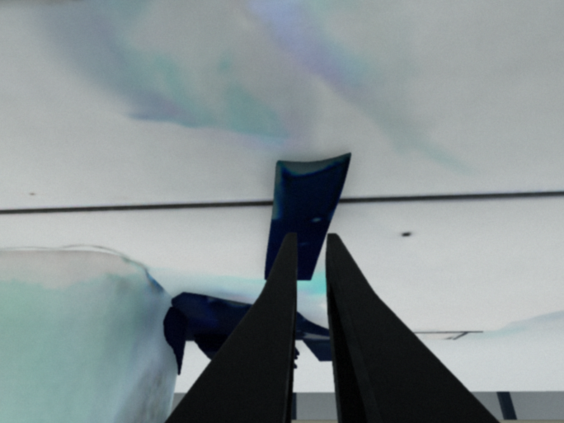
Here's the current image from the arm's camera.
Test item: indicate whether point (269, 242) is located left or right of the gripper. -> To line up with point (269, 242), the gripper must shift left.
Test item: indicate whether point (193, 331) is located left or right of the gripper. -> To line up with point (193, 331), the gripper must shift left.
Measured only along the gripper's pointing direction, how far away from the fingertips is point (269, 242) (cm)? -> The approach-axis offset between the TCP and point (269, 242) is 2.2cm.
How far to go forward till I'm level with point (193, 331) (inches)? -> The approach depth from the fingertips to point (193, 331) is about 2.3in.
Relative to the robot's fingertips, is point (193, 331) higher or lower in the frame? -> Point (193, 331) is lower in the frame.
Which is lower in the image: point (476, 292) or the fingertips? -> Point (476, 292) is lower in the image.
